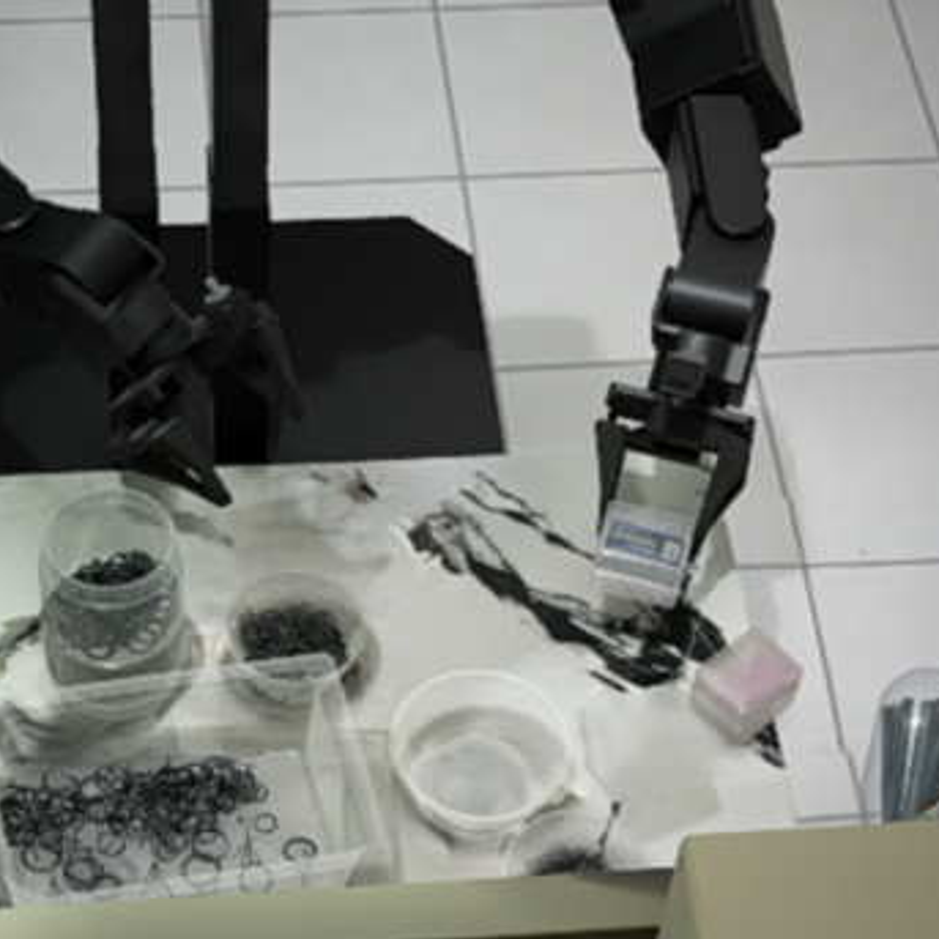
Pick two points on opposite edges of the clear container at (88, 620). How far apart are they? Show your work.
Real size ≈ 11.6 cm
Edge pixels: (110, 487), (110, 665)
Apparent size = 665 − 487 = 178 px
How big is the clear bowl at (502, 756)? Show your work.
Real size ≈ 12.1 cm
Edge pixels: (388, 750), (572, 750)
Apparent size = 572 − 388 = 184 px
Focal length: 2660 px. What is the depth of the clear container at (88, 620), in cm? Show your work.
Distance = focal length × real size / apparent size = 2660 × 11.6 / 178 = 173.3 cm
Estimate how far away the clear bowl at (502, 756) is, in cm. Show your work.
Distance = focal length × real size / apparent size = 2660 × 12.1 / 184 = 174.9 cm
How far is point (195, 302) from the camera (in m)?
2.66
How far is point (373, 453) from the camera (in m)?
2.55
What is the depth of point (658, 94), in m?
1.97
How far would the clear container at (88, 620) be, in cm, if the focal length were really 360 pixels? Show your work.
Distance = focal length × real size / apparent size = 360 × 11.6 / 178 = 23.5 cm
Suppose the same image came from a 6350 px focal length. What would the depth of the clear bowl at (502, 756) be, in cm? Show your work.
Distance = focal length × real size / apparent size = 6350 × 12.1 / 184 = 417.6 cm
